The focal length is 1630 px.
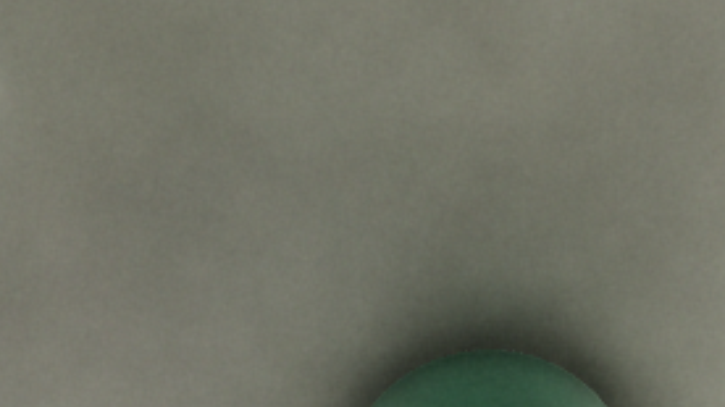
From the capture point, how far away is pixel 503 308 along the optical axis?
0.16m

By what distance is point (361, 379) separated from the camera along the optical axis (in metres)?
0.16

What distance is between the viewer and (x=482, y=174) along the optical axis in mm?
159

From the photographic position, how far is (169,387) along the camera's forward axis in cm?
16.5

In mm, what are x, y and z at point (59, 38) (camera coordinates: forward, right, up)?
(158, -29, 16)

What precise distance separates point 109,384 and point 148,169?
0.89 inches

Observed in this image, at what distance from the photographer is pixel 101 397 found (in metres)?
0.17

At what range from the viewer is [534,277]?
16.1 cm

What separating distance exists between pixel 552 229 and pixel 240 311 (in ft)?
0.10

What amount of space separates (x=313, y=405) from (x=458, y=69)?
3.7cm

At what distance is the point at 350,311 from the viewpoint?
16.2cm

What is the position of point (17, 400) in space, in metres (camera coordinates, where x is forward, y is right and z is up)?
(0.166, -0.035, -0.020)

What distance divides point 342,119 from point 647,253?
0.03 m

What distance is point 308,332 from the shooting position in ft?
0.53

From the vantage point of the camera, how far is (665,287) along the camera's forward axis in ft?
0.53

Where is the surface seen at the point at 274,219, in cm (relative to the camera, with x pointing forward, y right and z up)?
(16.1, -0.9, -0.2)

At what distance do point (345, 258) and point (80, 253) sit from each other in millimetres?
26
